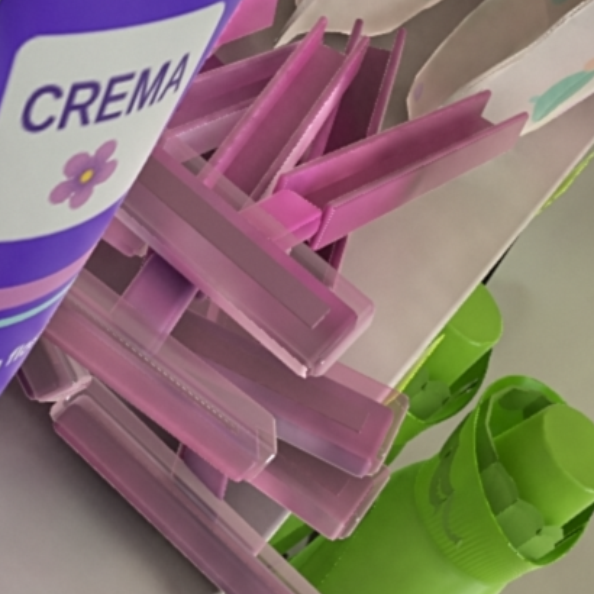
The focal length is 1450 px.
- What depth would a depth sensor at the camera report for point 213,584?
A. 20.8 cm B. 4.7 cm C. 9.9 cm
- A
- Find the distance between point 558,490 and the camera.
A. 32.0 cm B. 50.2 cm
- B
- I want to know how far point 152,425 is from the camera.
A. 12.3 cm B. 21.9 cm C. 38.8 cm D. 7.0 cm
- B
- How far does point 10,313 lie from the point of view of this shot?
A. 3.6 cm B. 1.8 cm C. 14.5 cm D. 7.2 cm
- C
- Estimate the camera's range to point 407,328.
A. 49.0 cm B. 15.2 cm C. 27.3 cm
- C
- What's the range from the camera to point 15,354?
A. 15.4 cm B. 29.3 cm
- A
